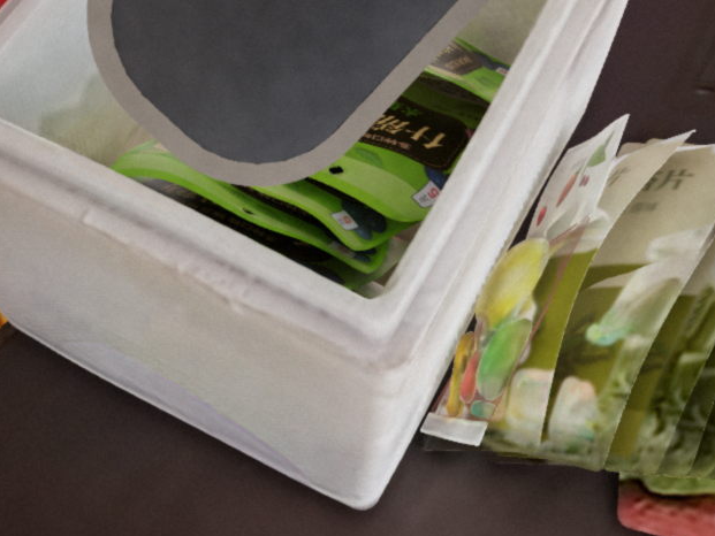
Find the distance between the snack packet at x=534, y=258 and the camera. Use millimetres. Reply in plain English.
Around 561 millimetres.

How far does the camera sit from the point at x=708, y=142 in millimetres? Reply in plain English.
Roughly 679 millimetres from the viewpoint.

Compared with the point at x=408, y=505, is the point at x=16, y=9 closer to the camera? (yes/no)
Yes

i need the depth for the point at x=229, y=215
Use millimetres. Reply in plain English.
That's 527 millimetres.

